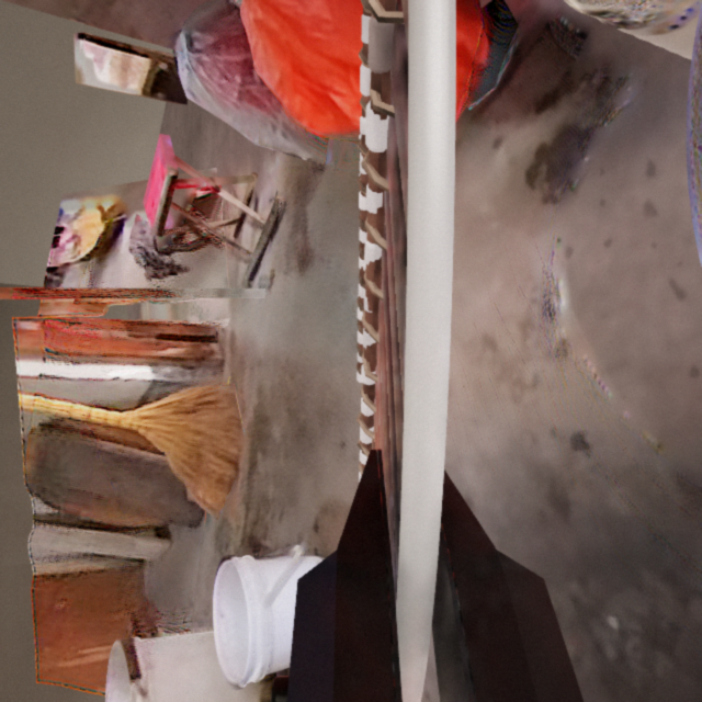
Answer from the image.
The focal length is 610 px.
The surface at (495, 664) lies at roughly 6.6 cm from the camera.
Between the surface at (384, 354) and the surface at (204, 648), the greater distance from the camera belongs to the surface at (204, 648).
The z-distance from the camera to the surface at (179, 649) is 147.7 cm.
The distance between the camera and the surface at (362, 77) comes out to 19.9 cm.
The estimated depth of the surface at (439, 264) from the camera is 6.6 cm.
